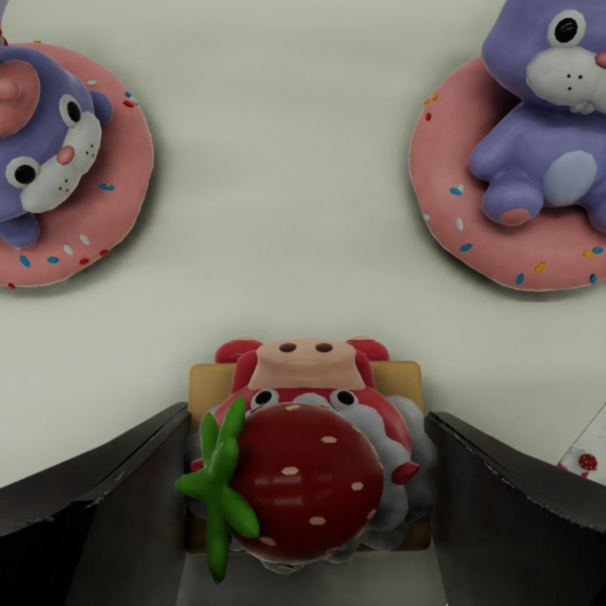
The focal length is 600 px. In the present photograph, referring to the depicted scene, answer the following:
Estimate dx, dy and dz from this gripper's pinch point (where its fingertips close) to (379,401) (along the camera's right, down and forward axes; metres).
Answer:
(0.013, -0.004, -0.026)

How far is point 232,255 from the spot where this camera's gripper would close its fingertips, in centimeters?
4.6

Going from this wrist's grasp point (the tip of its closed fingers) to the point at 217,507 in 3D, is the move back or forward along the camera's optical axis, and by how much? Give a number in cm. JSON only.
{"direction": "back", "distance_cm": 5.6}

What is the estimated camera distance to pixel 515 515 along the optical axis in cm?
7.7

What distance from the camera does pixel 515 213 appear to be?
4.99 inches

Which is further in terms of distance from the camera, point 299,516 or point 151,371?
point 151,371

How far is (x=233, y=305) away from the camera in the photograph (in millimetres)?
152

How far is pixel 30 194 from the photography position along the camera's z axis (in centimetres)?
11.8

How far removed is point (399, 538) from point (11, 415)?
0.320 feet

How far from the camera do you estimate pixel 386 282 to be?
0.501ft

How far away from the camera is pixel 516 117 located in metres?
0.127

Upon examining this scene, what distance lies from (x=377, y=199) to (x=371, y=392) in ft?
0.224

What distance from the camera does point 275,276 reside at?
0.153 m

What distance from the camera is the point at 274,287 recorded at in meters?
0.153

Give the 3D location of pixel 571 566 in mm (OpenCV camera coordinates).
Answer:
(28, 27, 62)

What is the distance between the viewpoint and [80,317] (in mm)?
151

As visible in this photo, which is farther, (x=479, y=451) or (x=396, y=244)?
(x=396, y=244)

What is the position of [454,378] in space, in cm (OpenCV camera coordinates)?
(3.8, 1.9, 14.8)

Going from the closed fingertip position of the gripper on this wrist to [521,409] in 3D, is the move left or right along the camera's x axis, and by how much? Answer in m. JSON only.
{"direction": "right", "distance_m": 0.053}

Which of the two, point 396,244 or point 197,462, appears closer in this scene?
point 197,462

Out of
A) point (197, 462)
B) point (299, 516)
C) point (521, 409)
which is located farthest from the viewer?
point (521, 409)

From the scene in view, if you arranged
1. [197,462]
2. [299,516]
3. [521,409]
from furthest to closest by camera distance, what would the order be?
[521,409] > [197,462] > [299,516]

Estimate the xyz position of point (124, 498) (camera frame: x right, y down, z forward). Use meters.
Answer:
(-0.023, 0.026, 0.078)

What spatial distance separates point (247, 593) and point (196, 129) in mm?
118

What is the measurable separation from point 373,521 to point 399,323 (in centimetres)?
7.0

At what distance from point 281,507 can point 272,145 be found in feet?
0.368

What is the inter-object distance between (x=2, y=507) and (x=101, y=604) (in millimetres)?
17
